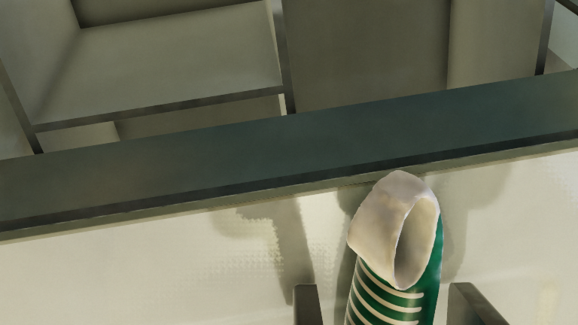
Operator: What is the depth value of the spot at pixel (427, 34)? Roughly is fine.
Robot: 26cm
Operator: depth from camera for the spot at pixel (330, 282)
Roughly is fine.
Robot: 17cm
Operator: Could you figure out which of the spot at pixel (275, 18) and the spot at pixel (442, 17) is farther away?
Robot: the spot at pixel (442, 17)
Operator: What is the depth value of the spot at pixel (283, 133)? Roughly is fine.
Robot: 16cm
Operator: What's the camera depth reading for the spot at pixel (518, 138)? Roughly is fine.
Robot: 15cm
Operator: What's the range from the camera to the spot at pixel (115, 239)? Roughly is fine.
Robot: 15cm
